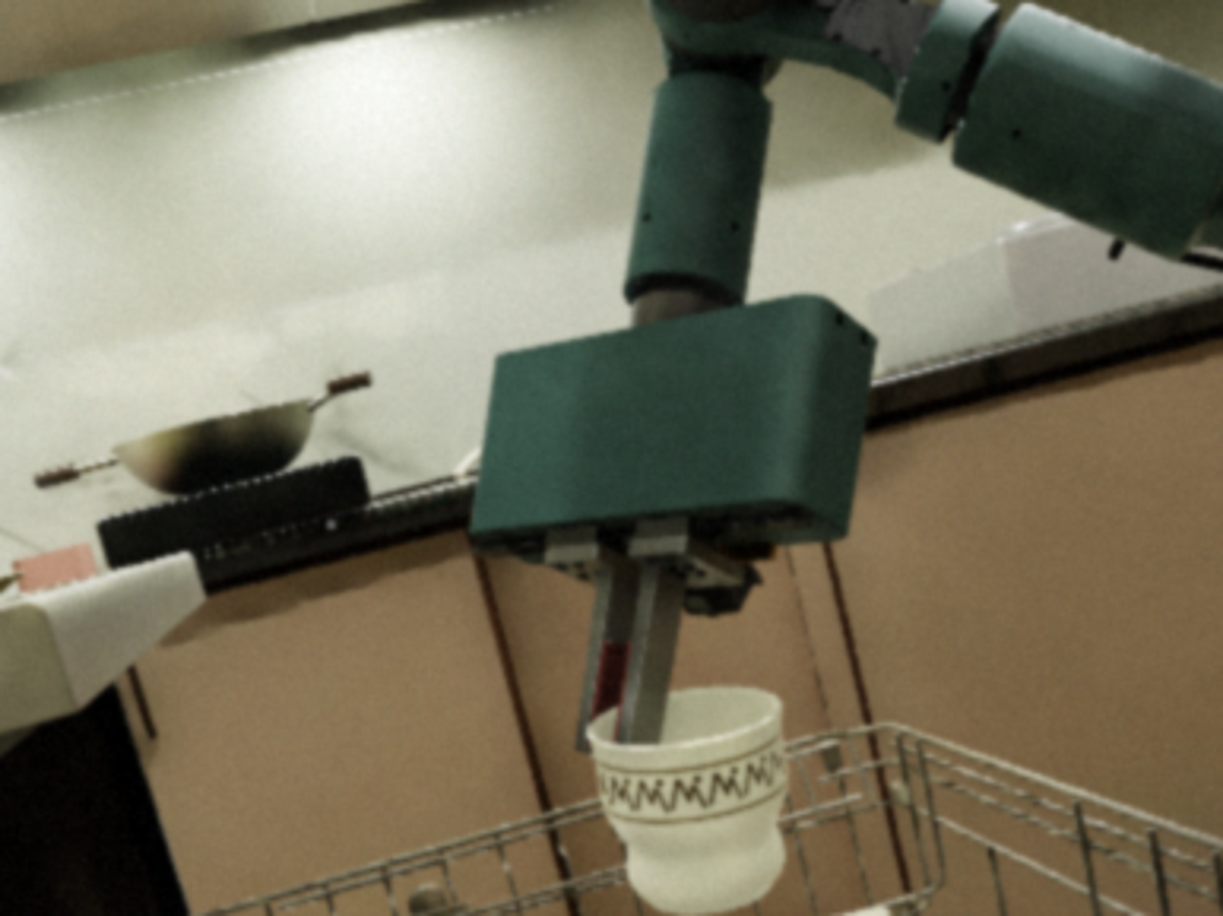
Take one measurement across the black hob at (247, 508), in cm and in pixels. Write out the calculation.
Actual span ≈ 29.7 cm
Edge pixels: (101, 545), (367, 479)
Span in pixels = √((367 − 101)² + (545 − 479)²) = 274 px
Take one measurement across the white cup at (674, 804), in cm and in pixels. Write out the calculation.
Actual span ≈ 6.1 cm
Edge pixels: (608, 816), (785, 786)
Span in pixels = √((785 − 608)² + (816 − 786)²) = 180 px
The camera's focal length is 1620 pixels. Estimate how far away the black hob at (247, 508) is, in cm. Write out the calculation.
Depth = focal length × actual span ÷ span in pixels = 1620 × 29.7 ÷ 274 = 175.6 cm
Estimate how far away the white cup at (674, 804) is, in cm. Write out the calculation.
Depth = focal length × actual span ÷ span in pixels = 1620 × 6.1 ÷ 180 = 54.9 cm
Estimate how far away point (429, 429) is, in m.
2.211
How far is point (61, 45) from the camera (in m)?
1.960
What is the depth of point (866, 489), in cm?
169.8
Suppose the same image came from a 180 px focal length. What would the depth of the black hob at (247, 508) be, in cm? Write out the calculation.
Depth = focal length × actual span ÷ span in pixels = 180 × 29.7 ÷ 274 = 19.5 cm
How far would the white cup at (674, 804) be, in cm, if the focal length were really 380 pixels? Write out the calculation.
Depth = focal length × actual span ÷ span in pixels = 380 × 6.1 ÷ 180 = 12.9 cm
